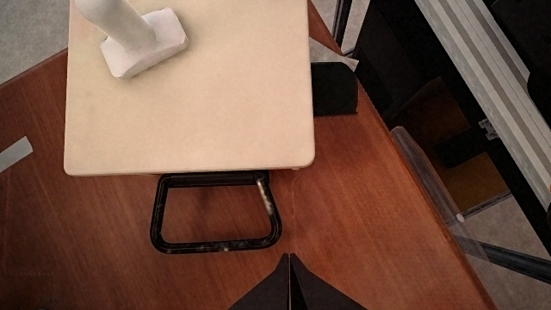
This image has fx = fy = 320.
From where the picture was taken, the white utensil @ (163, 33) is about 18 cm away.
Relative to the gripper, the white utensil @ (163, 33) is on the left.
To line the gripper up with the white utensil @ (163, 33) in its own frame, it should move 7 cm to the left and 13 cm up.
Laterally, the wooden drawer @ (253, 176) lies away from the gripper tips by 2 cm to the left.
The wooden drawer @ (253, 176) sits 23 cm from the camera.
